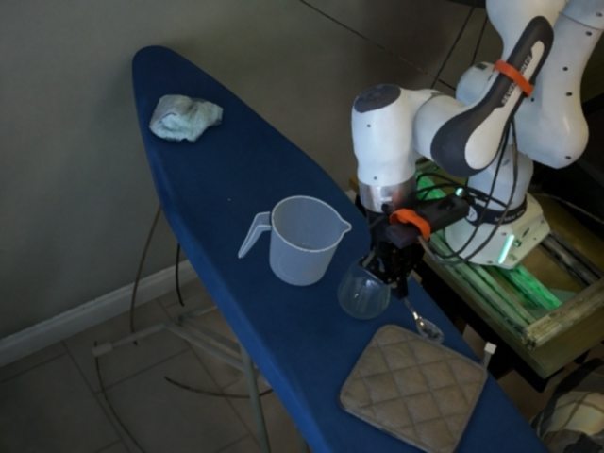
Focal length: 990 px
How far off is the silver spoon located at (438, 338) from whoever took this picture? Approximately 1.58 m.
Camera-wise, point (27, 194) or the beige quilted pot holder located at (418, 410), which is closer? The beige quilted pot holder located at (418, 410).
Which is nearest the camera out of the translucent measuring cup located at (305, 240) and point (384, 3)? The translucent measuring cup located at (305, 240).
Do you think point (217, 343) or point (61, 84) is closer to the camera? Point (61, 84).
How much distance separates the camera from point (280, 388)? Approximately 1.67 m.
Compute the depth of point (548, 183) in camera coordinates. Approximately 2.14 m.
Estimate the camera's range to point (488, 184). Approximately 1.83 m.
If you measured straight from point (27, 194) to the beige quilted pot holder located at (418, 410) with a ruler, what would you get? Approximately 1.14 m.
